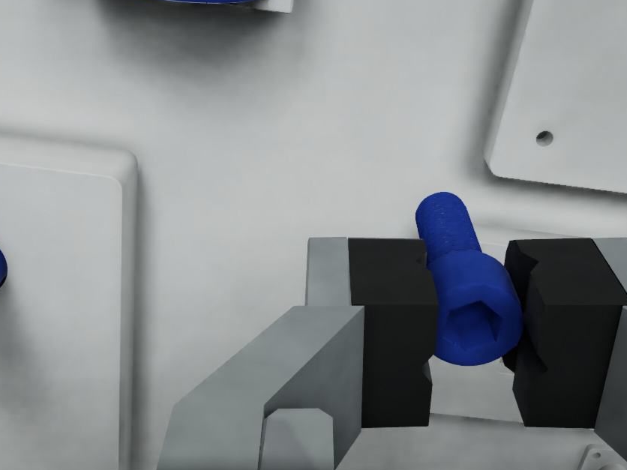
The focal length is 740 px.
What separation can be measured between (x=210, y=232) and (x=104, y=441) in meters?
0.059

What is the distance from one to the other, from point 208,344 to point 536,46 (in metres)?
0.103

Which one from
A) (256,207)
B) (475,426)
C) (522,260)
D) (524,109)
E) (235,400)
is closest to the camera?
(235,400)

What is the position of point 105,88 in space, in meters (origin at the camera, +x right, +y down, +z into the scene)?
(-0.043, -0.030, 0.151)

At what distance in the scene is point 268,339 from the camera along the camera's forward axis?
0.073 meters

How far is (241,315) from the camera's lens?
0.179 meters

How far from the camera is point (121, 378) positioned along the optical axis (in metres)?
0.174

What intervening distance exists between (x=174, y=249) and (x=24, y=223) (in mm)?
33

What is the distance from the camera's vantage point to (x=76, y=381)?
0.172 metres

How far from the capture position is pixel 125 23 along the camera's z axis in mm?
144

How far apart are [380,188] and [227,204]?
3.4 centimetres

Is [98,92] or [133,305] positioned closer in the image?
[98,92]

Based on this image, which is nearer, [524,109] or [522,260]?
[522,260]

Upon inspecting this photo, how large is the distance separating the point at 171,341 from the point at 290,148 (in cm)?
6.0

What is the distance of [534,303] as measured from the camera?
83mm

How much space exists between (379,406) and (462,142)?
3.28 inches

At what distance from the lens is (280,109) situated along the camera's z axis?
6.00 inches

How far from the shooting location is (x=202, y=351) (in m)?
0.184

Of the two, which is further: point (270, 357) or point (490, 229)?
point (490, 229)

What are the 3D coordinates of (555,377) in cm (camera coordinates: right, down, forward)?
(2.7, 1.6, 8.4)

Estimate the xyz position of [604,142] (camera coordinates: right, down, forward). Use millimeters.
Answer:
(58, -19, 146)

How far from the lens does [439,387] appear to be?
0.586ft

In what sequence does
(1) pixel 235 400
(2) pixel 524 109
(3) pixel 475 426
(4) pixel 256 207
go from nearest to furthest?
1. (1) pixel 235 400
2. (2) pixel 524 109
3. (4) pixel 256 207
4. (3) pixel 475 426
